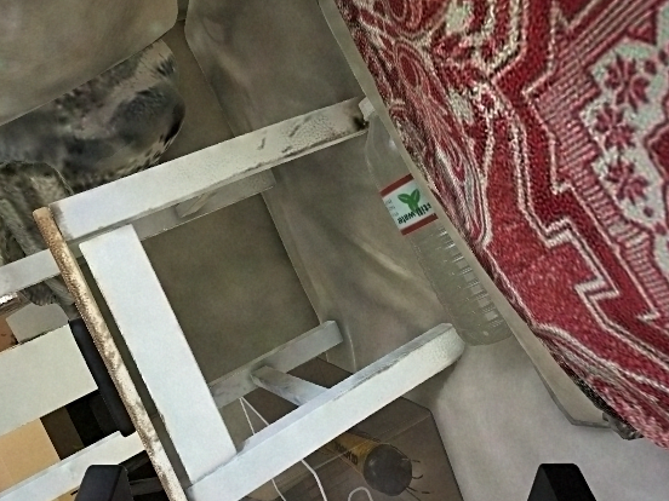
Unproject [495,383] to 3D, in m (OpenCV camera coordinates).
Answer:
(0.132, 0.110, 0.455)

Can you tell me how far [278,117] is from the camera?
651 millimetres

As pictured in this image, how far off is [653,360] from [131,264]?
1.086 feet

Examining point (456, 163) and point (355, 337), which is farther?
point (355, 337)

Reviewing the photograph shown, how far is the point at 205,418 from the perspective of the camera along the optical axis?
408mm

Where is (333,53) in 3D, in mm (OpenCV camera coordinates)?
(-1, -191, 523)

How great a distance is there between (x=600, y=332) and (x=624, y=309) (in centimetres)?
2.0

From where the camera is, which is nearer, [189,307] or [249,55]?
[249,55]

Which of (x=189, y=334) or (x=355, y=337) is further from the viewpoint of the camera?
(x=189, y=334)

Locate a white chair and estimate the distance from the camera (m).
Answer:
(121, 264), 0.391 m

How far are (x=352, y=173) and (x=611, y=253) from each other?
1.284 feet

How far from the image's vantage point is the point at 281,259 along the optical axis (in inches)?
33.74

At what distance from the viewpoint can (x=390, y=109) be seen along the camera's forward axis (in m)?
0.293

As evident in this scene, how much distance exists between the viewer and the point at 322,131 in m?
0.464

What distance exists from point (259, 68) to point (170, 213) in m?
0.209

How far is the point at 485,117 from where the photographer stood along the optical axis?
21.5cm

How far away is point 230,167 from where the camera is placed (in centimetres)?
42.7

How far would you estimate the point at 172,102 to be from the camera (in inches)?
28.01
